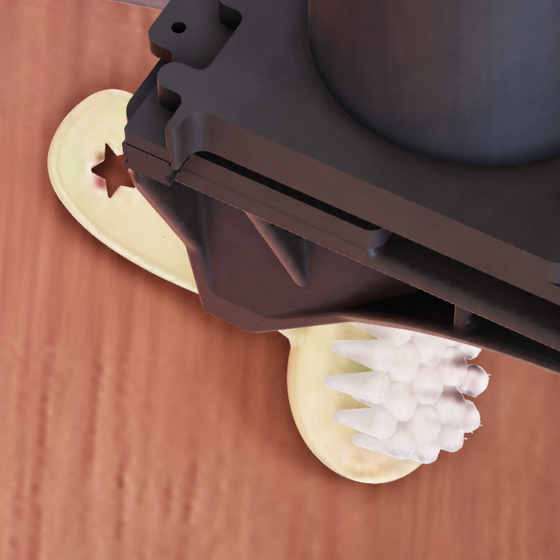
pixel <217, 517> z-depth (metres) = 0.603
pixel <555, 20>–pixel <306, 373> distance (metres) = 0.143
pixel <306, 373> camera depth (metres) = 0.597
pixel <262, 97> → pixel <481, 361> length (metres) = 0.146
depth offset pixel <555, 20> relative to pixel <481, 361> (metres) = -0.167
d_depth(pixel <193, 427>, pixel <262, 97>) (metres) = 0.100
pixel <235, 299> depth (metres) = 0.592
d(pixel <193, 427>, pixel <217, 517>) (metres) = 0.018
